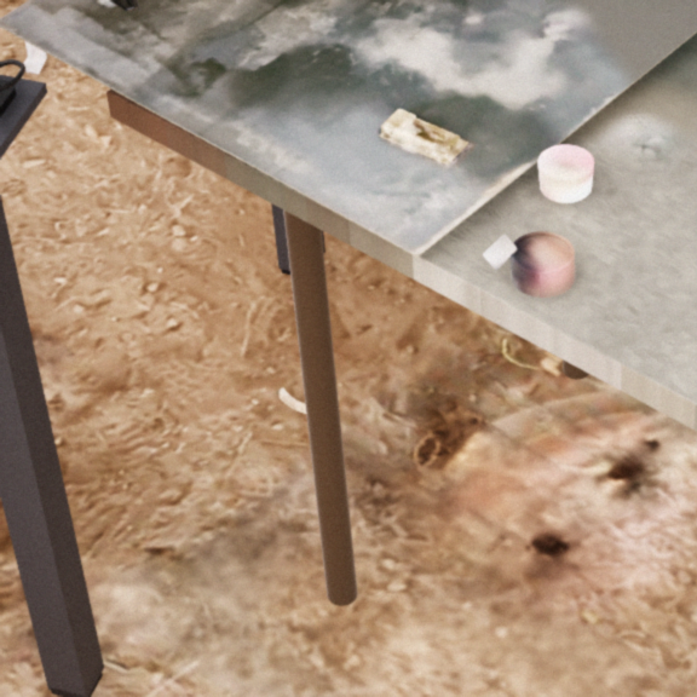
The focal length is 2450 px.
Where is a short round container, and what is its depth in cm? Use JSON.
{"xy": [542, 274], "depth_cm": 220.9}
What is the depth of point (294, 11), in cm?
251.0
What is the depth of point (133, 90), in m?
2.427
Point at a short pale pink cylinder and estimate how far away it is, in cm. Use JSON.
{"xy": [566, 176], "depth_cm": 230.3}
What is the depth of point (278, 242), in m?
3.392
